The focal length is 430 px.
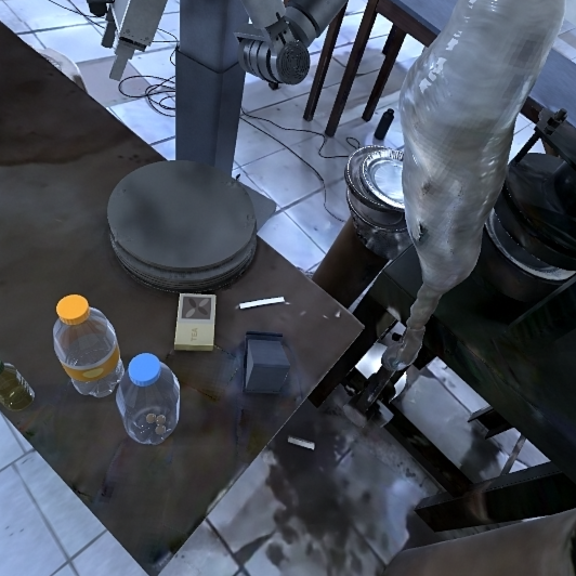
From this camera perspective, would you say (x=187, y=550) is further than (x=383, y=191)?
Yes

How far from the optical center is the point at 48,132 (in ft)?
2.84

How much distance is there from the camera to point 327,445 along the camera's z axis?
1.46m

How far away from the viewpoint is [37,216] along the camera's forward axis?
0.77m

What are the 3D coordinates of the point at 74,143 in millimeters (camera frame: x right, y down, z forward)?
(-417, -287, 865)

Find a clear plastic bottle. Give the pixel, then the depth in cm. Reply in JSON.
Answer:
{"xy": [101, 370], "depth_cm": 55.2}

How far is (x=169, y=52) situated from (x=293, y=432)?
2149 millimetres

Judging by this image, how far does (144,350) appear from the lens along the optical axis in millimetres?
682

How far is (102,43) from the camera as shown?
710 millimetres

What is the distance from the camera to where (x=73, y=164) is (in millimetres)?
838

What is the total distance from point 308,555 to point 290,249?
1.09 meters

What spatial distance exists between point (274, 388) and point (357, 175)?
73.0cm

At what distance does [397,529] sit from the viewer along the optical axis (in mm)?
1370

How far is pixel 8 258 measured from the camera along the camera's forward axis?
716 mm

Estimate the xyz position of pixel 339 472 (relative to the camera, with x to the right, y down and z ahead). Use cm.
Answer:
(17.3, 59.4, 142.4)

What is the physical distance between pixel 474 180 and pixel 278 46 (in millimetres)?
427

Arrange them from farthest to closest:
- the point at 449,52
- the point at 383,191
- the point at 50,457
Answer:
the point at 383,191 → the point at 50,457 → the point at 449,52

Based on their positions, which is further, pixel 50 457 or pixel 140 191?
pixel 140 191
